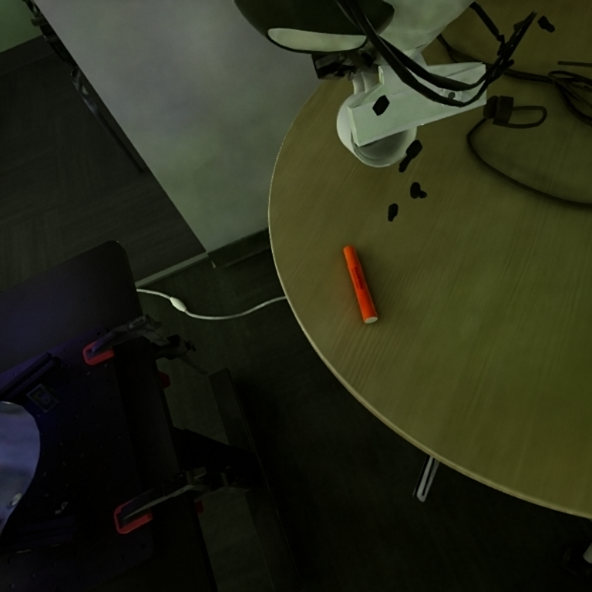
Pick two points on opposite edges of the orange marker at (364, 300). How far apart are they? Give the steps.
Real span ≈ 9.0 cm
Edges: (353, 261), (371, 322)
Span in the image = √((371 - 353)² + (322 - 261)²) = 64 px
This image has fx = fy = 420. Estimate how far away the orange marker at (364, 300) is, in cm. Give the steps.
Distance from the camera = focal length × real span / span in the image = 420 × 9.0 / 64 = 59.1 cm
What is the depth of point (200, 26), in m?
0.862
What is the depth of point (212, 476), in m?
0.524
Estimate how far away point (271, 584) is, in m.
1.073
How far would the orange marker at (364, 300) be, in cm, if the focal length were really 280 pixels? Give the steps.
Distance from the camera = focal length × real span / span in the image = 280 × 9.0 / 64 = 39.4 cm
